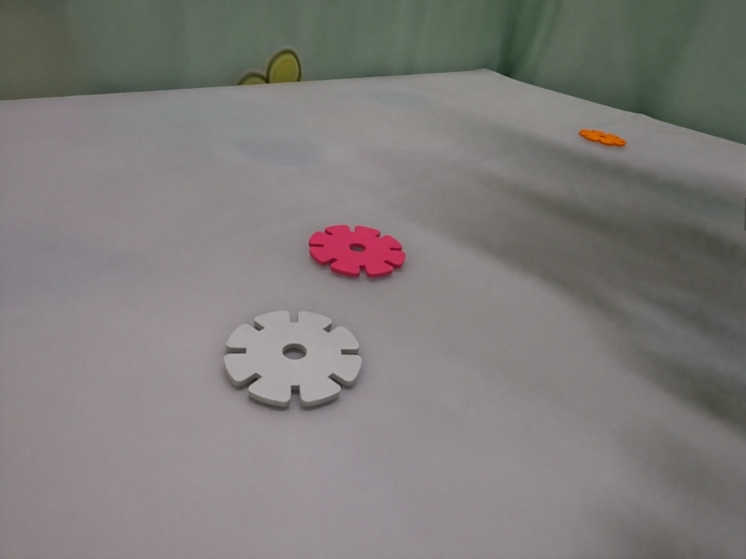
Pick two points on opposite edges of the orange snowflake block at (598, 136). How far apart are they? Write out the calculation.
True size ≈ 3.2 cm
Edges: (579, 131), (625, 144)
Apparent size = √((625 - 579)² + (144 - 131)²) = 48 px
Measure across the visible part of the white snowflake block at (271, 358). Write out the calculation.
True size ≈ 3.2 cm
Edges: (223, 358), (362, 358)
Apparent size = 362 - 223 = 139 px
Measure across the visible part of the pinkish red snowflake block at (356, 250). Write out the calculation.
True size ≈ 3.2 cm
Edges: (309, 249), (405, 253)
Apparent size = √((405 - 309)² + (253 - 249)²) = 96 px
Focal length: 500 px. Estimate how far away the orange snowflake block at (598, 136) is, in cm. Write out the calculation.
Distance from the camera = focal length · true size / apparent size = 500 · 3.2 / 48 = 33.3 cm
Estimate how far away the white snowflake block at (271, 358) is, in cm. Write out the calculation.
Distance from the camera = focal length · true size / apparent size = 500 · 3.2 / 139 = 11.5 cm
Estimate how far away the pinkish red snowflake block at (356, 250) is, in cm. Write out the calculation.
Distance from the camera = focal length · true size / apparent size = 500 · 3.2 / 96 = 16.7 cm
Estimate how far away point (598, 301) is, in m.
0.17
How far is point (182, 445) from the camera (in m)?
0.10
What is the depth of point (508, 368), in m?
0.13
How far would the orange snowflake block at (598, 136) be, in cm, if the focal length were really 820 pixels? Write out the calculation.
Distance from the camera = focal length · true size / apparent size = 820 · 3.2 / 48 = 54.7 cm
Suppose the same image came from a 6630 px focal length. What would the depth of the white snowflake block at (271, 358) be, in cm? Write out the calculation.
Distance from the camera = focal length · true size / apparent size = 6630 · 3.2 / 139 = 152.6 cm
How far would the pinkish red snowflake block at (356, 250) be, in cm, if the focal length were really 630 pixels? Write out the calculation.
Distance from the camera = focal length · true size / apparent size = 630 · 3.2 / 96 = 21.0 cm
